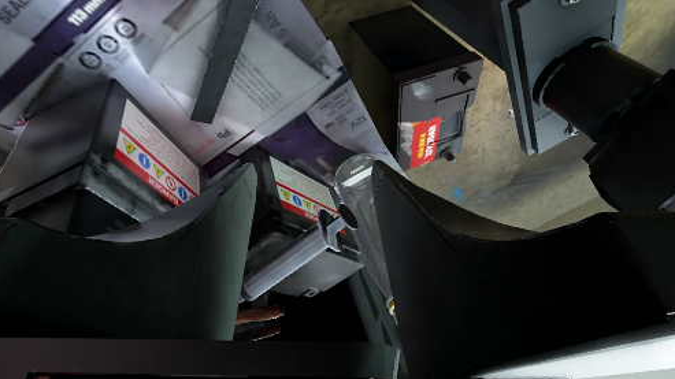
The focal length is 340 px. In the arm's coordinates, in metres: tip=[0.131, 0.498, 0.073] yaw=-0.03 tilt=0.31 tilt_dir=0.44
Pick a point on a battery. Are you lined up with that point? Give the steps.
Battery: at (71, 137)
Where the gripper would land: (264, 36)
Gap right in the picture ≈ -0.119 m
Gap up in the picture ≈ -0.017 m
Picture right, in the arm's axes = (cos(yaw), sin(yaw)) = (cos(-0.03), sin(-0.03)) = (1.000, -0.030)
Picture up, in the arm's axes = (-sin(yaw), cos(yaw)) = (0.030, 1.000)
Move = gap right · picture right + gap up · picture up = -0.119 · (1.000, -0.030) + (-0.017) · (0.030, 1.000) = (-0.120, -0.013) m
Target = tip + move = (0.131, 0.498) + (-0.120, -0.013) = (0.011, 0.485) m
Distance to move = √((-0.120)² + (-0.013)²) = 0.121 m
Lined up (within 0.02 m)? 0.121 ≥ 0.02, so no
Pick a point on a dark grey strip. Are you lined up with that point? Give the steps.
Dark grey strip: at (212, 97)
Where the gripper would land: (264, 36)
Gap right in the picture ≈ -0.043 m
Gap up in the picture ≈ -0.037 m
Picture right, in the arm's axes = (cos(yaw), sin(yaw)) = (cos(-0.03), sin(-0.03)) = (1.000, -0.030)
Picture up, in the arm's axes = (-sin(yaw), cos(yaw)) = (0.030, 1.000)
Move = gap right · picture right + gap up · picture up = -0.043 · (1.000, -0.030) + (-0.037) · (0.030, 1.000) = (-0.044, -0.036) m
Target = tip + move = (0.131, 0.498) + (-0.044, -0.036) = (0.087, 0.462) m
Distance to move = √((-0.044)² + (-0.036)²) = 0.057 m
Lined up (within 0.02 m)? 0.057 ≥ 0.02, so no
